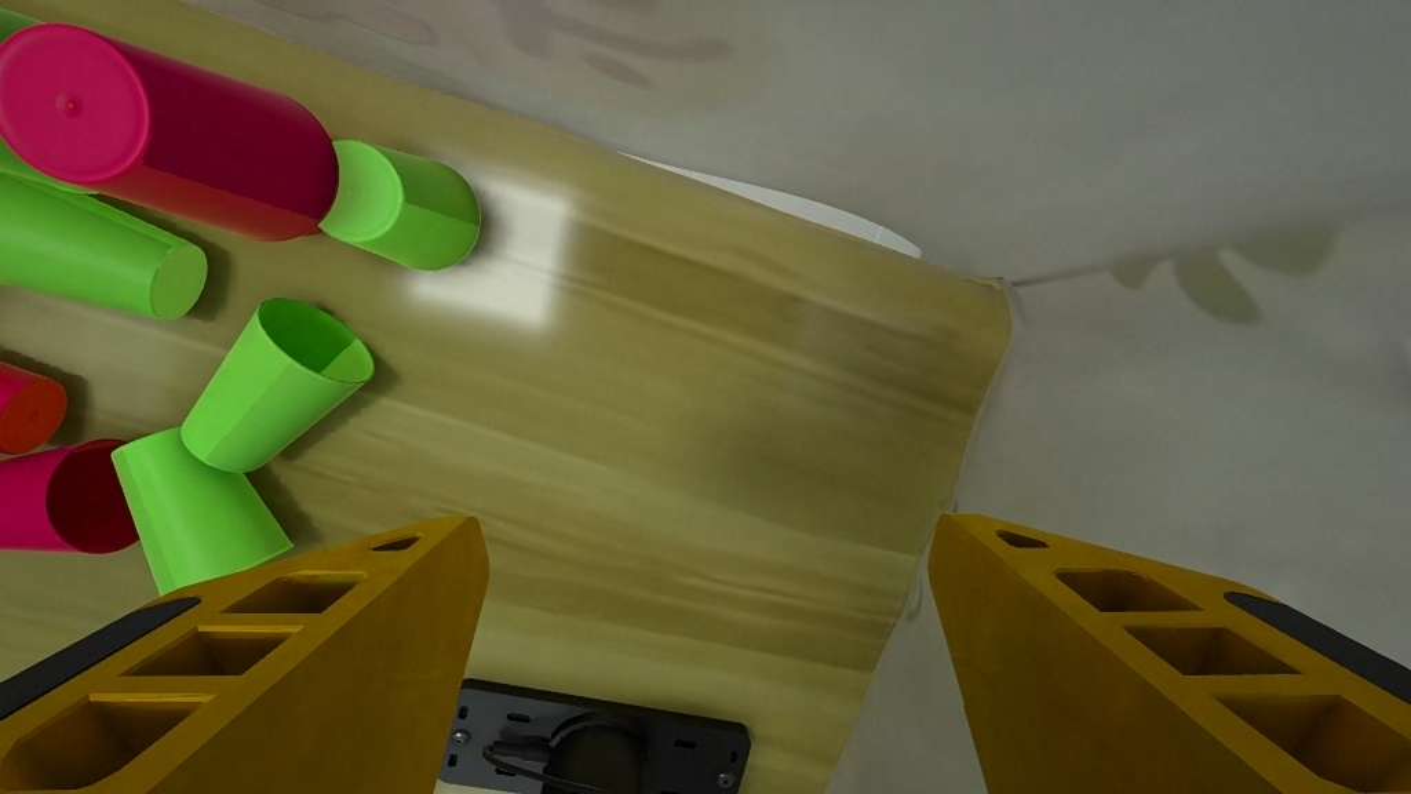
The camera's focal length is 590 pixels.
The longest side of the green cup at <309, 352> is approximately 9.6 cm.
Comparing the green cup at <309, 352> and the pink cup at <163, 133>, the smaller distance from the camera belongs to the pink cup.
